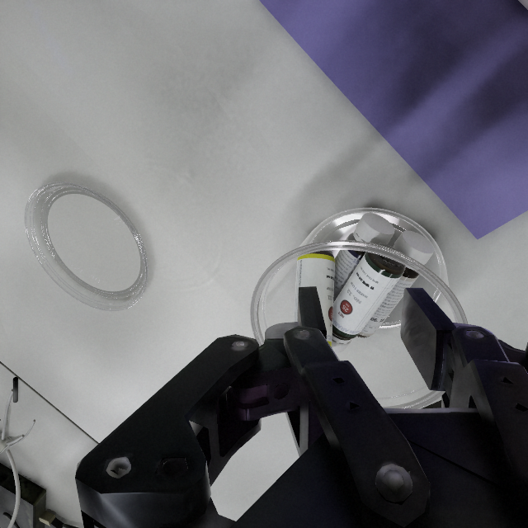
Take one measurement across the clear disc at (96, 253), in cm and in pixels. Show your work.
Real span ≈ 12.2 cm
Opposite edges: (34, 191), (141, 298)
Span in the image = sqrt((141 - 34)^2 + (298 - 191)^2) = 151 px
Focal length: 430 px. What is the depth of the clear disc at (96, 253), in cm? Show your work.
Depth = focal length * real span / span in the image = 430 * 12.2 / 151 = 34.7 cm
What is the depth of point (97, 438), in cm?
54.9
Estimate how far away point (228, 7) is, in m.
0.242
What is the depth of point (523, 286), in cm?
26.2
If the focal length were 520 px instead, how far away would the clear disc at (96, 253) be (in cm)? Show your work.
Depth = focal length * real span / span in the image = 520 * 12.2 / 151 = 42.0 cm
